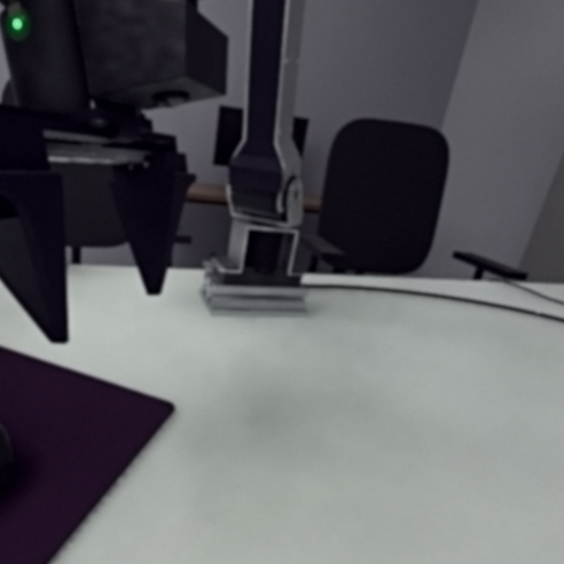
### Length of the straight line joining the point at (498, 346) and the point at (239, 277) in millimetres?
about 339 mm

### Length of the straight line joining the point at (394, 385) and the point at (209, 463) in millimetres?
about 215 mm

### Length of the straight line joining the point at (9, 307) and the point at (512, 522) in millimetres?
about 469 mm

